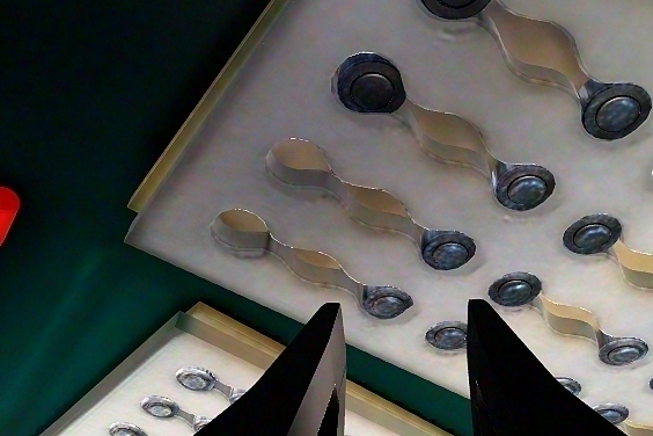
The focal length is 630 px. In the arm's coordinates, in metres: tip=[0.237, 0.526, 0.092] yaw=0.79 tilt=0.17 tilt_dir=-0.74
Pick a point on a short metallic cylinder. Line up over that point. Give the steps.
Short metallic cylinder: pixel (441, 254)
Going straight down, the gripper lands at: (402, 233)
Offset right in the image ≈ 0.008 m
Offset up in the image ≈ -0.006 m
Image right, in the arm's axes = (cos(yaw), sin(yaw)) = (cos(0.79), sin(0.79)) = (0.704, 0.710)
Image up, in the arm's axes = (-sin(yaw), cos(yaw)) = (-0.710, 0.704)
Move = offset right * image right + offset up * image up = 0.008 * (0.704, 0.710) + (-0.006) * (-0.710, 0.704) = (0.010, 0.001) m
Target = tip + move = (0.237, 0.526) + (0.010, 0.001) = (0.247, 0.527) m
Length of the move = sqrt(0.010^2 + 0.001^2) = 0.010 m
Lined up to begin with (within 0.02 m)? 0.010 < 0.02, so yes
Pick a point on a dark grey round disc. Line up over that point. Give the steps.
Dark grey round disc: pixel (523, 195)
Going straight down, the gripper lands at: (402, 233)
Offset right in the image ≈ 0.024 m
Offset up in the image ≈ 0.010 m
Image right, in the arm's axes = (cos(yaw), sin(yaw)) = (cos(0.79), sin(0.79)) = (0.704, 0.710)
Image up, in the arm's axes = (-sin(yaw), cos(yaw)) = (-0.710, 0.704)
Move = offset right * image right + offset up * image up = 0.024 * (0.704, 0.710) + 0.010 * (-0.710, 0.704) = (0.010, 0.024) m
Target = tip + move = (0.237, 0.526) + (0.010, 0.024) = (0.247, 0.550) m
Length of the move = sqrt(0.010^2 + 0.024^2) = 0.026 m
Lined up to begin with (within 0.02 m)? 0.026 >= 0.02, so no
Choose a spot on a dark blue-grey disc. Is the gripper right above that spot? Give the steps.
Dark blue-grey disc: pixel (623, 107)
Going straight down, the gripper lands at: (402, 233)
Offset right in the image ≈ 0.040 m
Offset up in the image ≈ 0.030 m
Image right, in the arm's axes = (cos(yaw), sin(yaw)) = (cos(0.79), sin(0.79)) = (0.704, 0.710)
Image up, in the arm's axes = (-sin(yaw), cos(yaw)) = (-0.710, 0.704)
Move = offset right * image right + offset up * image up = 0.040 * (0.704, 0.710) + 0.030 * (-0.710, 0.704) = (0.007, 0.050) m
Target = tip + move = (0.237, 0.526) + (0.007, 0.050) = (0.244, 0.576) m
Length of the move = sqrt(0.007^2 + 0.050^2) = 0.050 m
Lined up (within 0.02 m)? 0.050 >= 0.02, so no
